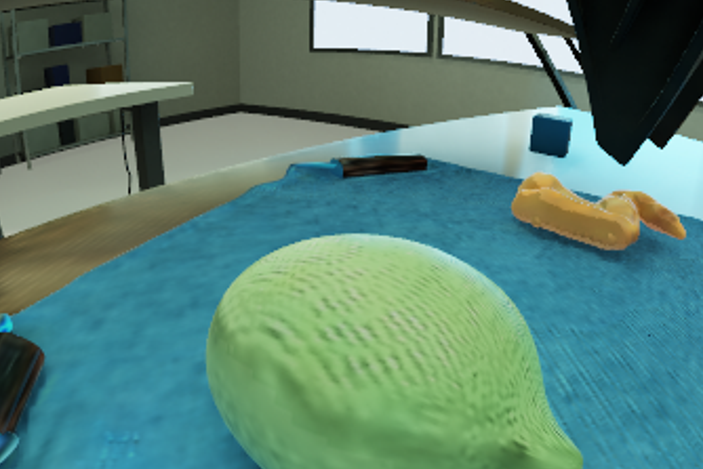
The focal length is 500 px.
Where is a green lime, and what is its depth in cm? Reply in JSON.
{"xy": [365, 430], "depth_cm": 5.4}
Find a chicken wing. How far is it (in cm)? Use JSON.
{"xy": [535, 209], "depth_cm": 19.0}
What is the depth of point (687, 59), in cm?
10.4
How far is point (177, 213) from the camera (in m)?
0.210
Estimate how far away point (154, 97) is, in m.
0.844
